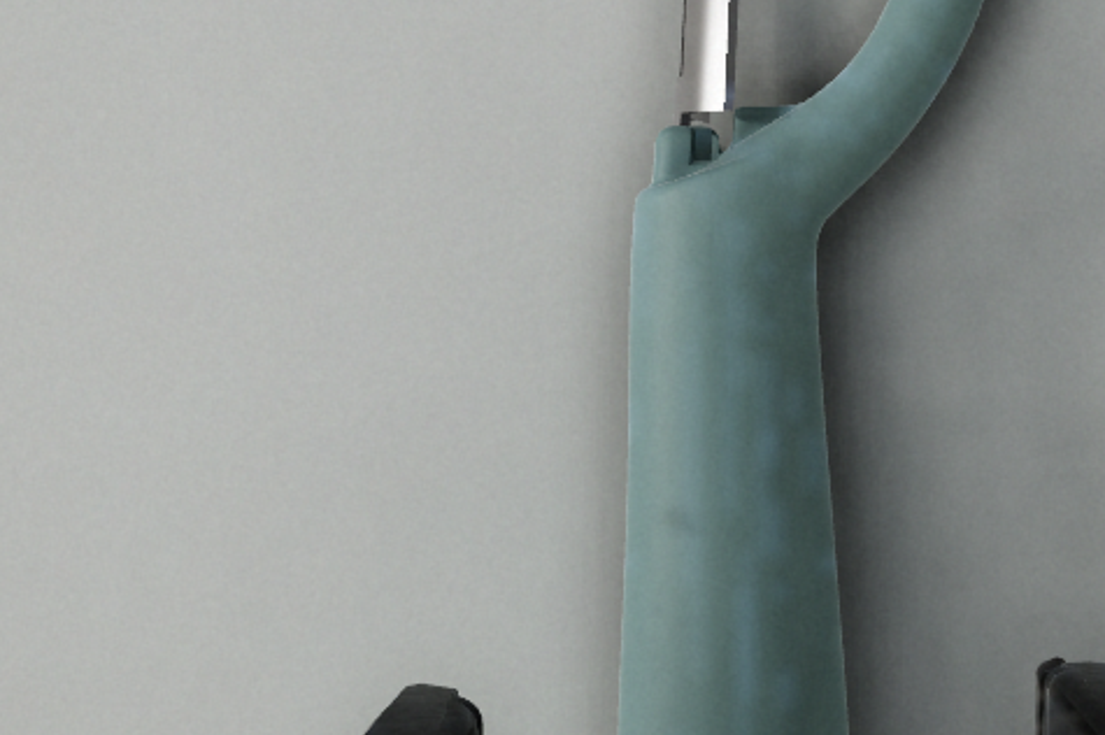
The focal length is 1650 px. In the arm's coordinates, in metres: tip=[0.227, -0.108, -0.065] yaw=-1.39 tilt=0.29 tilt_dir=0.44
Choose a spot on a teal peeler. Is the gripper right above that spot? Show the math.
Teal peeler: at (694, 643)
Going straight down, the gripper lands at: (783, 705)
Error right in the picture ≈ -0.007 m
Error up in the picture ≈ 0.005 m
Picture right, in the arm's axes = (cos(yaw), sin(yaw)) = (cos(-1.39), sin(-1.39)) = (0.180, -0.984)
Picture up, in the arm's axes = (-sin(yaw), cos(yaw)) = (0.984, 0.180)
Move = error right × picture right + error up × picture up = -0.007 × (0.180, -0.984) + 0.005 × (0.984, 0.180) = (0.004, 0.008) m
New position = tip + move = (0.227, -0.108) + (0.004, 0.008) = (0.231, -0.100) m
Distance to move = √(0.004² + 0.008²) = 0.009 m
Lined up (within 0.02 m)? 0.009 < 0.02, so yes
